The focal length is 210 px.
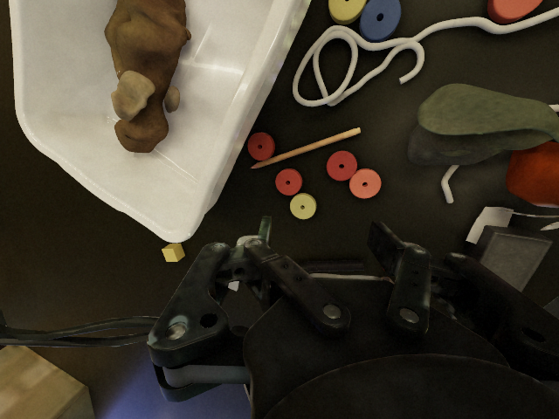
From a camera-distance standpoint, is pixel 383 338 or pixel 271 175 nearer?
pixel 383 338

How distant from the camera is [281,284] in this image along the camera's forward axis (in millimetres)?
85

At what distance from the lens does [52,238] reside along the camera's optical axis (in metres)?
0.532

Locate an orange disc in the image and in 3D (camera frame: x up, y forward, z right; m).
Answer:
(355, 188), at (0.027, 0.268, 0.097)

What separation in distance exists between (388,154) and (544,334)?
0.218m

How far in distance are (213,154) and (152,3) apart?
0.596ft

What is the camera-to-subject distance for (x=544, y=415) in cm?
3.1

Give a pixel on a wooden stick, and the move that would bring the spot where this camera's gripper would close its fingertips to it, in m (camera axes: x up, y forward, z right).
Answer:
(298,151), offset (0.088, 0.106, -0.007)

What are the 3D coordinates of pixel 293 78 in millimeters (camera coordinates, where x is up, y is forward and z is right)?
(158, 257, 16)

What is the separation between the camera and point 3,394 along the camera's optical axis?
0.743m

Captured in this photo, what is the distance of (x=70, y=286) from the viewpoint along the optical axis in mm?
590

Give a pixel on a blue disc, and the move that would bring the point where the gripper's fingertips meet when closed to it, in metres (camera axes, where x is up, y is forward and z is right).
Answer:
[393, 12], offset (0.201, 0.032, 0.078)

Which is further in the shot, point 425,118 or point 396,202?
point 396,202

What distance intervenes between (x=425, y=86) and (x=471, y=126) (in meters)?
0.081

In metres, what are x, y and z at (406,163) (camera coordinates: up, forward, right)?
(0.055, 0.253, 0.151)

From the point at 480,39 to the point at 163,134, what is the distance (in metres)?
0.374

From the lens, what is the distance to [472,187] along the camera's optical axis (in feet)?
0.793

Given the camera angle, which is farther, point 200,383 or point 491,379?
point 200,383

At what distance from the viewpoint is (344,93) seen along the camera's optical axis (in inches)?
9.43

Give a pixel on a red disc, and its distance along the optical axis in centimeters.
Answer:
(345, 171), 26.5 centimeters

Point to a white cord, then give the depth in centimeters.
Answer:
(402, 41), 21.0 centimeters

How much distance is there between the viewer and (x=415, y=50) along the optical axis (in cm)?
21.2
